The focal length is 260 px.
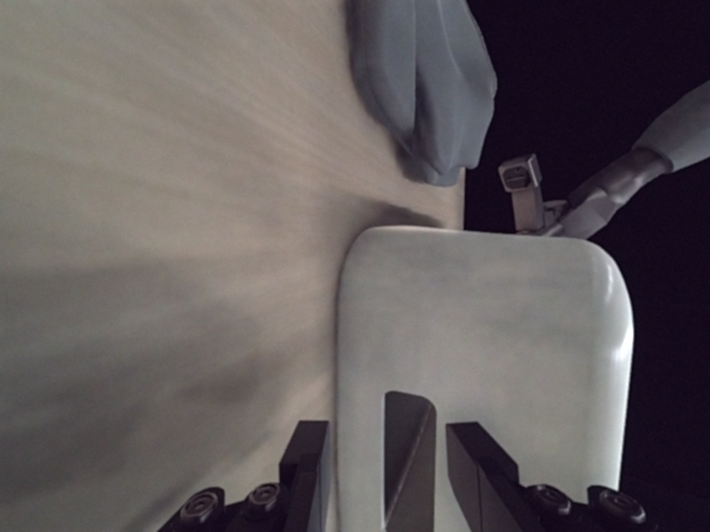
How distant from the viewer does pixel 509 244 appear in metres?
0.097

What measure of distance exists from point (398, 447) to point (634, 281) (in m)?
1.497

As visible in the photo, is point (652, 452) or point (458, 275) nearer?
point (458, 275)

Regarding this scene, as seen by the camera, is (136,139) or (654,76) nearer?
(136,139)

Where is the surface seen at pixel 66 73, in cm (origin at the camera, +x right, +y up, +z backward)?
(-4.4, 2.9, -4.0)

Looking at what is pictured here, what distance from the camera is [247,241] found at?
0.229ft

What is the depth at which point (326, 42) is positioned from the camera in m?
0.098

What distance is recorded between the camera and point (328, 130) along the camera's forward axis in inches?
3.99

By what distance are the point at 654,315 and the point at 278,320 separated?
1.575 m

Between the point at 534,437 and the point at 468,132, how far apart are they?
0.213 meters

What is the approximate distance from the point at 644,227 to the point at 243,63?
164.7 cm

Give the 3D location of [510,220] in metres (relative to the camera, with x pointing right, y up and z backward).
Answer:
(0.804, 0.236, -1.340)

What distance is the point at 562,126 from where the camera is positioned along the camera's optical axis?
4.157 feet

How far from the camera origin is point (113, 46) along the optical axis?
44 mm

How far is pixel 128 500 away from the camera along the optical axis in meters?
0.049

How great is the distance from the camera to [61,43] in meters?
0.039

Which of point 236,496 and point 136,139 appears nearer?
point 136,139

